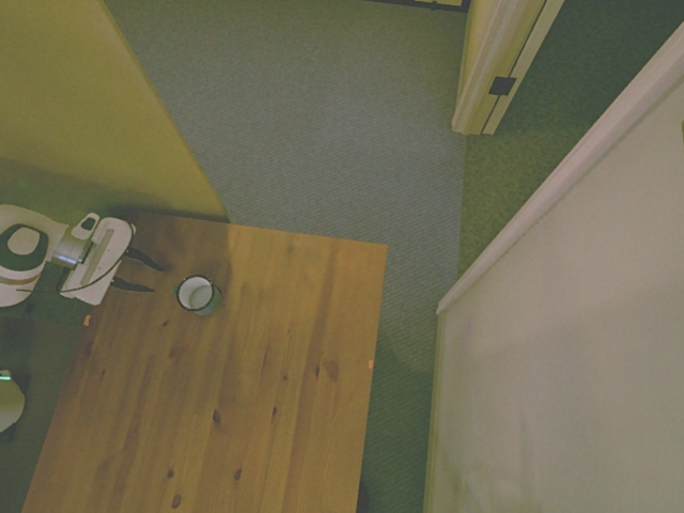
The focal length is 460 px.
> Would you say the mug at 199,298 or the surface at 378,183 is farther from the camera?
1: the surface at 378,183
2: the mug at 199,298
1
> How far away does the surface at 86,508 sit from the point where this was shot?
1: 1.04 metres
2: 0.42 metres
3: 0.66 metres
1
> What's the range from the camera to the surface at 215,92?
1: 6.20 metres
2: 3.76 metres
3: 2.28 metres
3
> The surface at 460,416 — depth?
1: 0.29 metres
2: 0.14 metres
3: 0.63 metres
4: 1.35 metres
4
